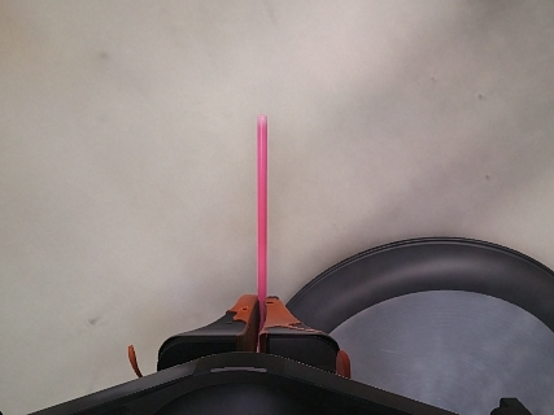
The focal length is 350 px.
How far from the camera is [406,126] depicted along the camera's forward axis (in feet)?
0.699

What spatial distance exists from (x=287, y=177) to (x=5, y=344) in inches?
9.78

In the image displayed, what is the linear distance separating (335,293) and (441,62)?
0.155m

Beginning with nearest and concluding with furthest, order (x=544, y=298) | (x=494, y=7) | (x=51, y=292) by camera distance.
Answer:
(x=494, y=7) → (x=544, y=298) → (x=51, y=292)

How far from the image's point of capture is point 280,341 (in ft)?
0.351

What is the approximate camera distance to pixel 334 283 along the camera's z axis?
231 mm

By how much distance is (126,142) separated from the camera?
0.734ft

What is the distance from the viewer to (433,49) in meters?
0.201

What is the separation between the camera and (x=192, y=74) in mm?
211

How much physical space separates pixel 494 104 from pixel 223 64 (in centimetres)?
16.4

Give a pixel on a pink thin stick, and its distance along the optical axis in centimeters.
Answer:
[261,261], 16.8 centimeters

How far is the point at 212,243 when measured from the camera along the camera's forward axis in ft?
0.783

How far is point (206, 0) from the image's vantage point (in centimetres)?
20.1

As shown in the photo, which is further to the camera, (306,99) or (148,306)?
(148,306)

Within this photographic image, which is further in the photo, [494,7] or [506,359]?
[506,359]

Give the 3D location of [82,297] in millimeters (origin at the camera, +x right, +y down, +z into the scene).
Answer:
(-140, 65, 254)

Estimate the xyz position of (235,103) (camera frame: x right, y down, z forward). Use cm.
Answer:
(-2.5, -6.4, 21.4)

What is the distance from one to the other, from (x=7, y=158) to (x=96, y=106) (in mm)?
72
